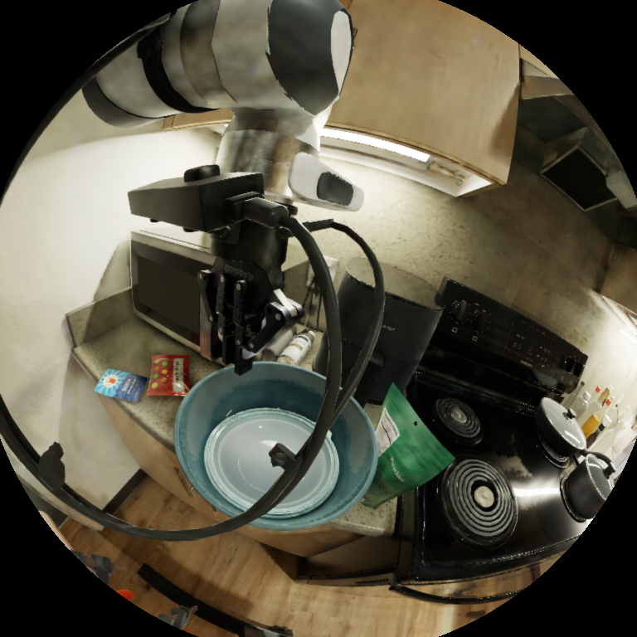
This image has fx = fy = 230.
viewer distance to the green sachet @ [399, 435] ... 11.9 in
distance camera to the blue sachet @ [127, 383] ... 15.0 in
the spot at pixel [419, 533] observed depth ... 8.8 in
